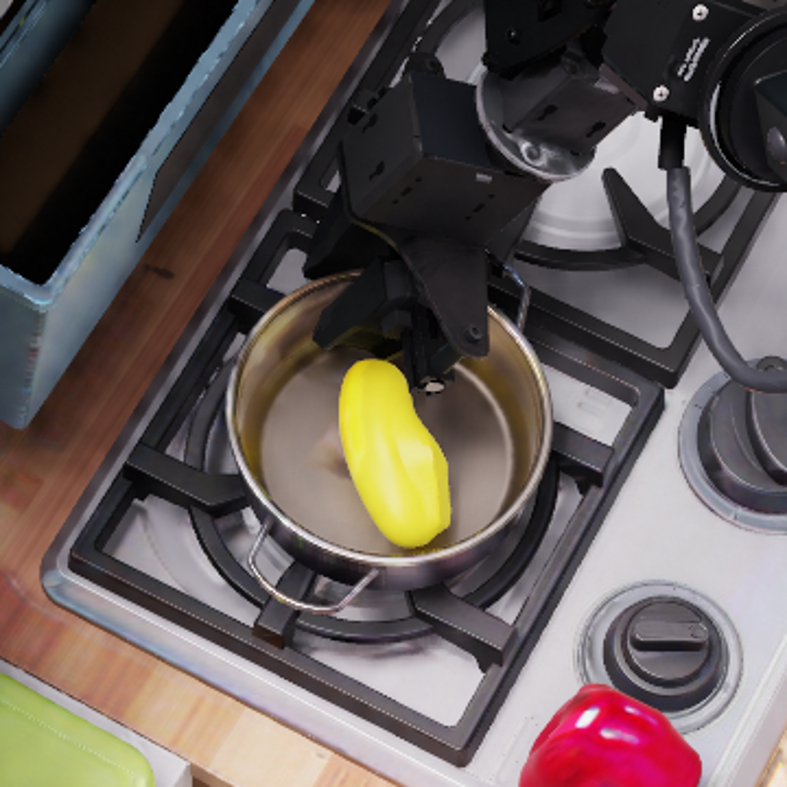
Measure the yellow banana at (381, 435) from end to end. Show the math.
Physical span ≈ 5.7 cm
Opposite edges: (348, 369), (432, 537)
Span in the image = √((432 - 348)² + (537 - 369)²) = 188 px
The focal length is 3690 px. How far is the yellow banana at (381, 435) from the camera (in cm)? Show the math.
Depth = focal length · physical span / span in the image = 3690 · 5.7 / 188 = 111.9 cm
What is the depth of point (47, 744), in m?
1.078
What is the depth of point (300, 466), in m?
1.091
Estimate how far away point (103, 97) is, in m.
1.022
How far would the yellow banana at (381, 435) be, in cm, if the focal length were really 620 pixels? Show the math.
Depth = focal length · physical span / span in the image = 620 · 5.7 / 188 = 18.8 cm
